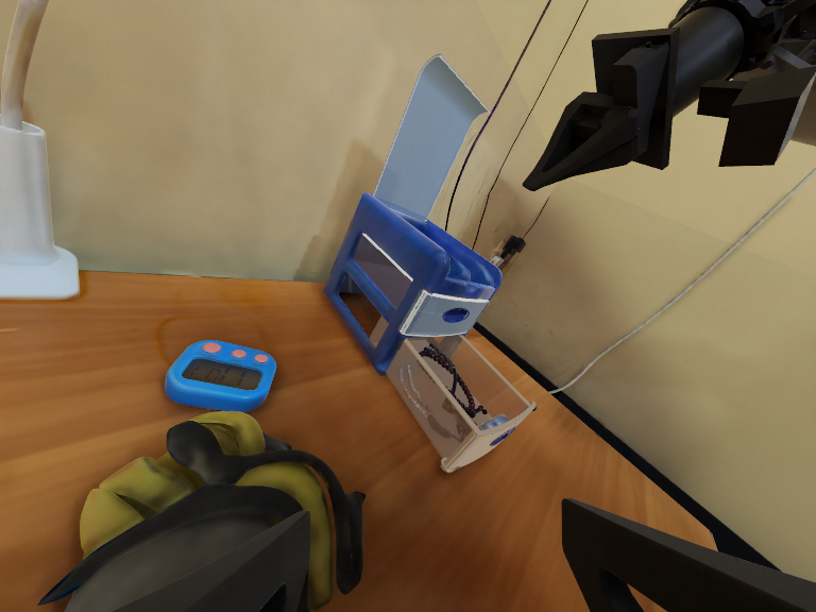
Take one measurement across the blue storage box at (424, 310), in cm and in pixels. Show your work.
Actual size ≈ 37.9 cm
Opposite edges: (396, 133), (449, 469)
Size in the image = √((449 - 396)² + (469 - 133)²) = 340 px
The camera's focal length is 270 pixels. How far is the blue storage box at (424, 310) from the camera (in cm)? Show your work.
Depth = focal length × actual size / size in the image = 270 × 37.9 / 340 = 30.1 cm
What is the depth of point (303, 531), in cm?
6.9
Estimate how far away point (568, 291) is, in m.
0.94
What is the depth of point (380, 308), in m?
0.32
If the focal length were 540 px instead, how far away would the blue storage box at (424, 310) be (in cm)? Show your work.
Depth = focal length × actual size / size in the image = 540 × 37.9 / 340 = 60.2 cm
